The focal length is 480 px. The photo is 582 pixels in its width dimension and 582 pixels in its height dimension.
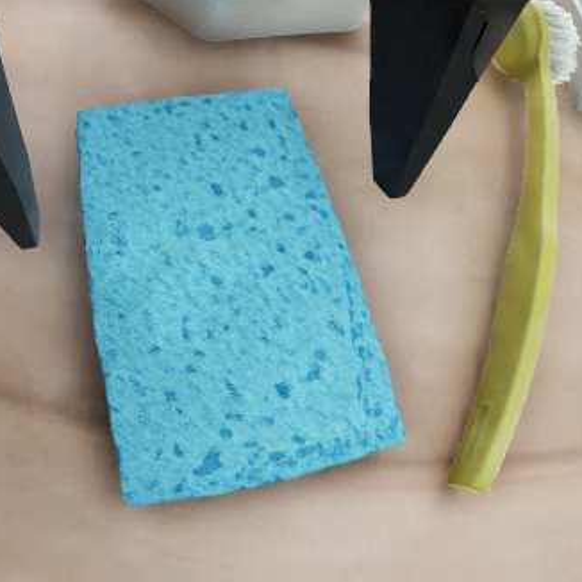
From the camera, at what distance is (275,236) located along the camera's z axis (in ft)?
0.380

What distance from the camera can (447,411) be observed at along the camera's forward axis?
0.127 m

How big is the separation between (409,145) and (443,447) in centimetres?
7.9

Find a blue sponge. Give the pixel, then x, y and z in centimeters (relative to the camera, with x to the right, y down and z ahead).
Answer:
(227, 300), at (-1.4, 0.2, 10.7)

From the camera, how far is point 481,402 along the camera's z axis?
0.124m

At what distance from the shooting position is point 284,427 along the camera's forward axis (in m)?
0.101

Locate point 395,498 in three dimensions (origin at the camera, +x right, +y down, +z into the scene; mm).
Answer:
(28, 54, 116)

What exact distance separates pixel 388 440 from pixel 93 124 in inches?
4.26

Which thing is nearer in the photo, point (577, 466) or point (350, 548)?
point (350, 548)

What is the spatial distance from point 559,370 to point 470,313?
39 mm

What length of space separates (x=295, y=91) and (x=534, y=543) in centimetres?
16.4

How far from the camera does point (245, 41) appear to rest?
0.517 ft

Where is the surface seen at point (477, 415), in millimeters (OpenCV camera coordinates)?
(51, 35, 123)

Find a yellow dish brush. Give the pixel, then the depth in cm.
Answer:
(531, 36), 15.7 cm

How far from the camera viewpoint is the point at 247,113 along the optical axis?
0.417 feet

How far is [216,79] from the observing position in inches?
5.83

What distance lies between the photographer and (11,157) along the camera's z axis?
0.075 metres

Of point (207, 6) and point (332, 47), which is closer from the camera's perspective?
point (207, 6)

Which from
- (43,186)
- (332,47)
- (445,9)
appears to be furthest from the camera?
(332,47)
